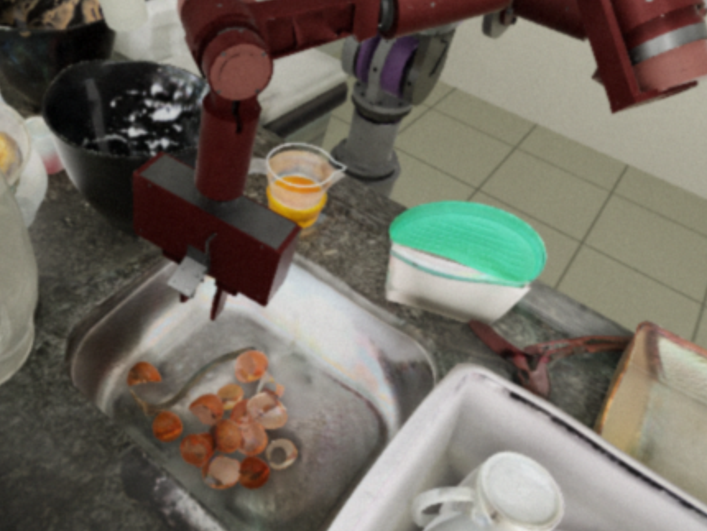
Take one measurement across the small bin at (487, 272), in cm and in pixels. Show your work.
Actual span ≈ 16.6 cm
Edge pixels: (389, 252), (540, 271)
Apparent span = √((540 − 389)² + (271 − 252)²) = 152 px
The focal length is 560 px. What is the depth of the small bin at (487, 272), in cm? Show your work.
Depth = focal length × actual span ÷ apparent span = 560 × 16.6 ÷ 152 = 61.2 cm
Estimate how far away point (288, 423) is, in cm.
76.8
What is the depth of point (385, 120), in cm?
110.0
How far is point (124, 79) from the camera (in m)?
0.778
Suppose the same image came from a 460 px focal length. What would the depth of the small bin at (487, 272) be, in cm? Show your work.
Depth = focal length × actual span ÷ apparent span = 460 × 16.6 ÷ 152 = 50.2 cm
